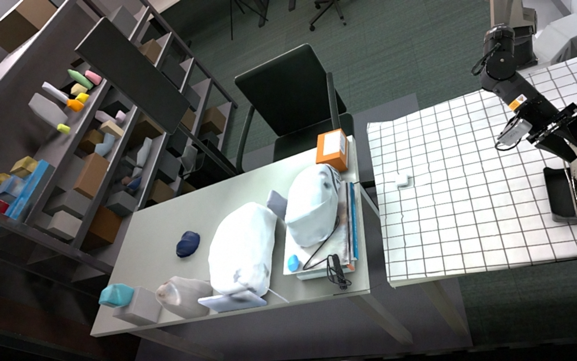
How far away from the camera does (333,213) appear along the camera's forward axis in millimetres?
1080

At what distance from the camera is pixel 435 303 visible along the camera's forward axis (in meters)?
1.223

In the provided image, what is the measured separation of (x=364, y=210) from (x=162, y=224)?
92.3 cm

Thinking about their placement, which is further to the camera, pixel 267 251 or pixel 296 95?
pixel 296 95

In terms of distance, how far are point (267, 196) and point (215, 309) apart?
455 mm

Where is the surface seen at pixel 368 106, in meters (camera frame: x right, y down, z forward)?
(0.554, -0.516, 2.558)

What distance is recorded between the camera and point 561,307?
1385 mm

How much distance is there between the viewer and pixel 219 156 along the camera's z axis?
2.380 metres

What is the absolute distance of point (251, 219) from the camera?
1.164 meters

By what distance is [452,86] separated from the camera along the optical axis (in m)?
2.266

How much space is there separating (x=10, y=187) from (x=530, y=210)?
6.380 feet

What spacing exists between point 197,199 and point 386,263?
3.110ft

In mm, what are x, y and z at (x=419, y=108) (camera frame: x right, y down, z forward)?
(820, -447, 2302)

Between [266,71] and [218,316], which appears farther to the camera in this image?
[266,71]

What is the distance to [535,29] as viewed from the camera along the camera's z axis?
103.5cm

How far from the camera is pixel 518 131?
0.706 metres

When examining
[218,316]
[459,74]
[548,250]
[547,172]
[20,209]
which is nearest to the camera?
[548,250]
